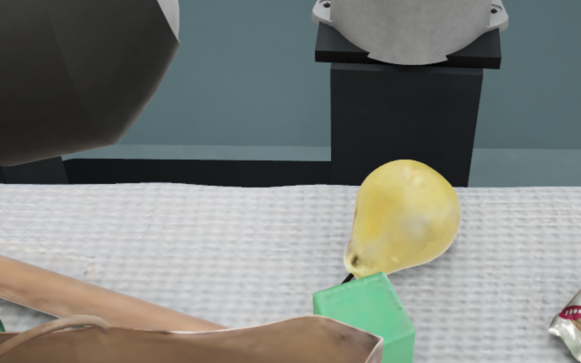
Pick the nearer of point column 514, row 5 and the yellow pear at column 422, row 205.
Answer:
the yellow pear at column 422, row 205
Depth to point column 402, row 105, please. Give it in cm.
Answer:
Point column 402, row 105 sits about 87 centimeters away.
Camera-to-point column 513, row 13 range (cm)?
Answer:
215 centimeters from the camera.
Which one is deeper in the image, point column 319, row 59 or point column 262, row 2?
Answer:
Probably point column 262, row 2.
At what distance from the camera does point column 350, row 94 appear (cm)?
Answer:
Close to 87 centimeters.
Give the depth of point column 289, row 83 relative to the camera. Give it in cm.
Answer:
200 centimeters from the camera.
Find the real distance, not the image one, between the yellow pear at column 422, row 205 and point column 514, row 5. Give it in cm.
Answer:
Looks like 167 centimeters.
